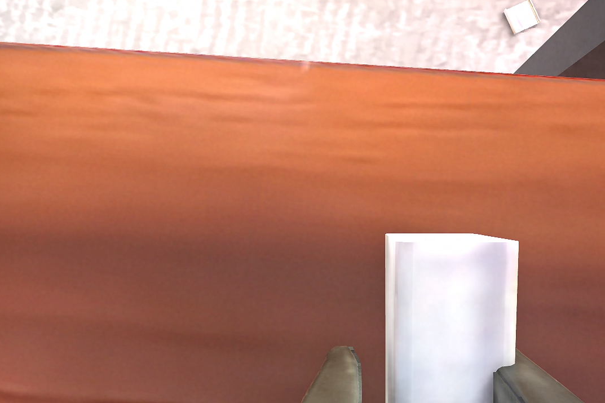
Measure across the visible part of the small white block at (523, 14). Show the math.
Physical size ≈ 4.9 cm
Endpoints: (508, 22), (535, 10)
Apparent size = √((535 − 508)² + (22 − 10)²) = 30 px
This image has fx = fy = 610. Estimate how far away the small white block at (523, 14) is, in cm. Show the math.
Distance = focal length × physical size / apparent size = 610 × 4.9 / 30 = 99.6 cm
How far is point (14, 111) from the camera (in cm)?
16.0
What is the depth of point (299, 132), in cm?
15.9
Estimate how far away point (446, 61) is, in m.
1.06
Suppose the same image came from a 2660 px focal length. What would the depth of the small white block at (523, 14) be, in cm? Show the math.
Distance = focal length × physical size / apparent size = 2660 × 4.9 / 30 = 434.5 cm
